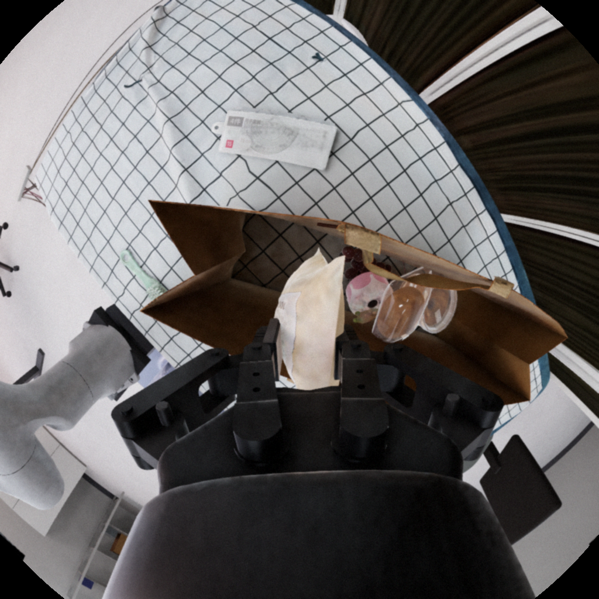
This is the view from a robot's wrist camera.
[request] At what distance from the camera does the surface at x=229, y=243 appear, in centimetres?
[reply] About 28.6 centimetres from the camera.
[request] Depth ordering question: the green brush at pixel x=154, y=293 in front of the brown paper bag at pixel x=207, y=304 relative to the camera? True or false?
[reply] False
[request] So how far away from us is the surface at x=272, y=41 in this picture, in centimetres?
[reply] The depth is 29.0 centimetres.
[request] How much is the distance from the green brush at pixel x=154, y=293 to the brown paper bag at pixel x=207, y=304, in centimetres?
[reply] Close to 23.7 centimetres.
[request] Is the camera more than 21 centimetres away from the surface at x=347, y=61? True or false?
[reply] True
